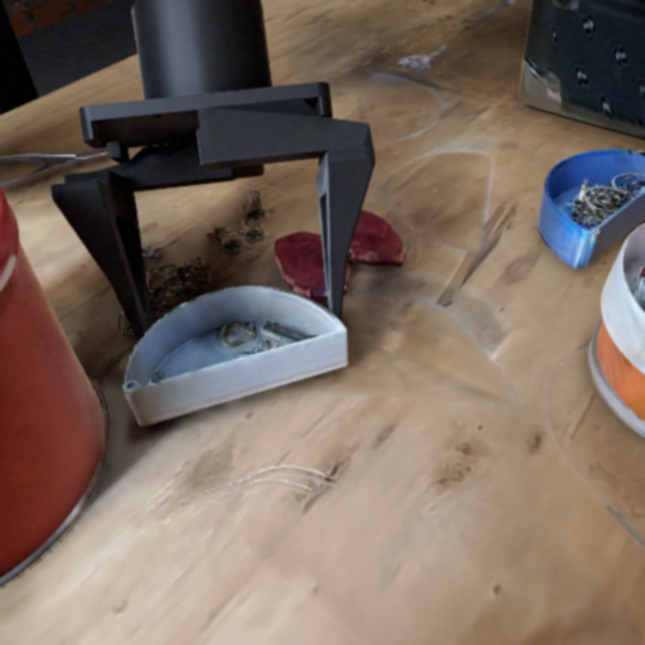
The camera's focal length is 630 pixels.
Q1. Along the camera's depth axis, how much farther is the pale grey half round tray at (174, 335) than the spot at pixel (202, 558)?
A1. 0.062 m

Q2. Taking depth into account, what's the distance between the spot at pixel (422, 151) and the white organizer stand at (615, 403)?
A2. 0.233 m

Q3. What's the range from the camera to the white organizer stand at (615, 403)?
A3. 0.275 m

Q4. closer one? the spot at pixel (11, 481) / the spot at pixel (529, 371)
A4. the spot at pixel (11, 481)

Q5. Is the spot at pixel (436, 178) nearer the camera than the spot at pixel (335, 422), or is it the reverse?
A5. the spot at pixel (335, 422)

